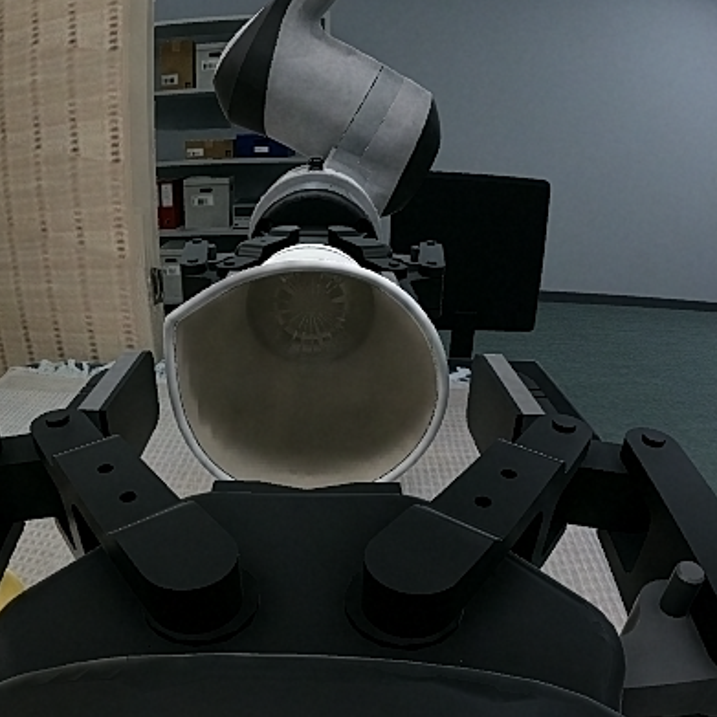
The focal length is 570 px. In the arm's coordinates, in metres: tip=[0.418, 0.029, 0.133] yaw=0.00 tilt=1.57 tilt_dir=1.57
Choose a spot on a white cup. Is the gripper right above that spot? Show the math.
White cup: at (340, 336)
Spot straight below the gripper: (312, 483)
Gap right in the image ≈ 0.010 m
Gap up in the image ≈ 0.073 m
Image right, in the arm's axes = (cos(yaw), sin(yaw)) = (cos(0.00), sin(0.00)) = (1.000, 0.000)
Image up, in the arm's axes = (-sin(yaw), cos(yaw)) = (0.000, 1.000)
Move = gap right × image right + gap up × image up = 0.010 × (1.000, 0.000) + 0.073 × (0.000, 1.000) = (0.010, 0.073) m
New position = tip + move = (0.418, 0.029) + (0.010, 0.073) = (0.428, 0.102) m
Distance to move = √(0.010² + 0.073²) = 0.074 m
Lined up (within 0.02 m)? 0.074 ≥ 0.02, so no
